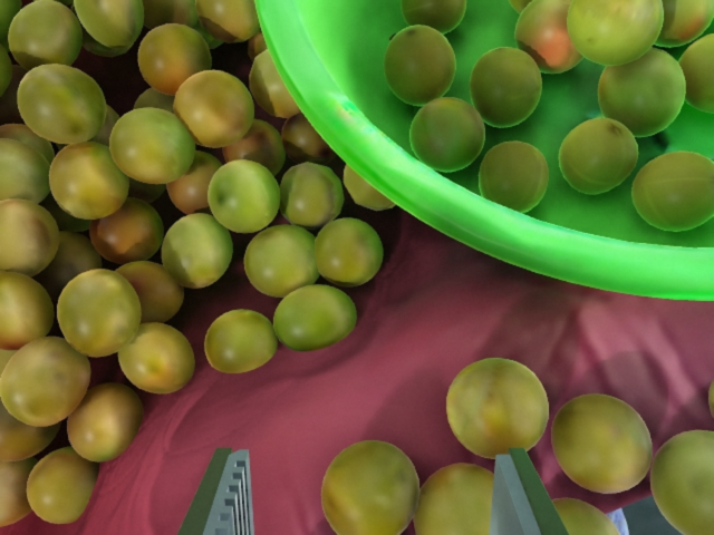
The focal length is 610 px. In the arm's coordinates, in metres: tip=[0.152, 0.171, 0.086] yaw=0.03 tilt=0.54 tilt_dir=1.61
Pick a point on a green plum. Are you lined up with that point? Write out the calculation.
Green plum: at (456, 136)
Where the gripper would land: (367, 467)
Gap right in the image ≈ 0.038 m
Gap up in the image ≈ 0.127 m
Image right, in the arm's axes = (cos(yaw), sin(yaw)) = (cos(0.03), sin(0.03)) = (1.000, 0.030)
Image up, in the arm's axes = (-sin(yaw), cos(yaw)) = (-0.030, 1.000)
Move = gap right × image right + gap up × image up = 0.038 × (1.000, 0.030) + 0.127 × (-0.030, 1.000) = (0.034, 0.128) m
Goal = tip + move = (0.152, 0.171) + (0.034, 0.128) = (0.186, 0.299) m
Length of the move = √(0.034² + 0.128²) = 0.132 m
Lined up (within 0.02 m)? 0.132 ≥ 0.02, so no
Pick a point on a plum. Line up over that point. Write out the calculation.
Plum: at (505, 71)
Where the gripper would land: (367, 467)
Gap right in the image ≈ 0.058 m
Gap up in the image ≈ 0.153 m
Image right, in the arm's axes = (cos(yaw), sin(yaw)) = (cos(0.03), sin(0.03)) = (1.000, 0.030)
Image up, in the arm's axes = (-sin(yaw), cos(yaw)) = (-0.030, 1.000)
Move = gap right × image right + gap up × image up = 0.058 × (1.000, 0.030) + 0.153 × (-0.030, 1.000) = (0.053, 0.155) m
Goal = tip + move = (0.152, 0.171) + (0.053, 0.155) = (0.205, 0.326) m
Length of the move = √(0.053² + 0.155²) = 0.164 m
Lined up already (within 0.02 m)? 0.164 ≥ 0.02, so no
